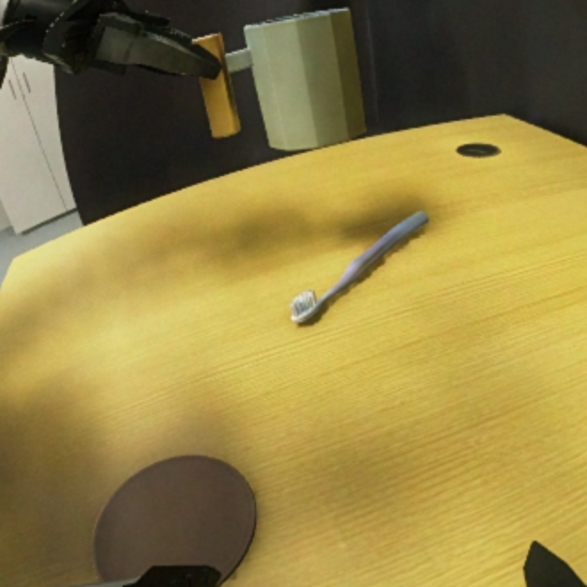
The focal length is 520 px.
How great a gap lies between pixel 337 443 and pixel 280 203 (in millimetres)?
375

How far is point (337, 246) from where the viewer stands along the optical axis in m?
0.490

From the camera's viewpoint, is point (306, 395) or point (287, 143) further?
point (287, 143)

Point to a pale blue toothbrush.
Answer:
(299, 312)

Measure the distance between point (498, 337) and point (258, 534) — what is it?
206mm

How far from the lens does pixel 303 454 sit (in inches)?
11.29

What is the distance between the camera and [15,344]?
0.486 meters

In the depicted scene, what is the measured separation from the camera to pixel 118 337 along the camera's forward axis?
1.449ft

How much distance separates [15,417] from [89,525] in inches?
6.20

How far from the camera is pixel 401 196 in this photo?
564 mm

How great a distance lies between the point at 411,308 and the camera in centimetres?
38.4

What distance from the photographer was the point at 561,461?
0.242m

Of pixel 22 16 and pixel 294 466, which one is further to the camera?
pixel 22 16

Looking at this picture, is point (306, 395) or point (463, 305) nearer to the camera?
point (306, 395)

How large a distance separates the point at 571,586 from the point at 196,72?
386 millimetres

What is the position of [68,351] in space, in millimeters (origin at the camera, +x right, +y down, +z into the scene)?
(-203, 43, 444)

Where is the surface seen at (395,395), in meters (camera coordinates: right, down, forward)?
(0.062, 0.062, 0.311)

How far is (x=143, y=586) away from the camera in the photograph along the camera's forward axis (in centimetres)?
8.3
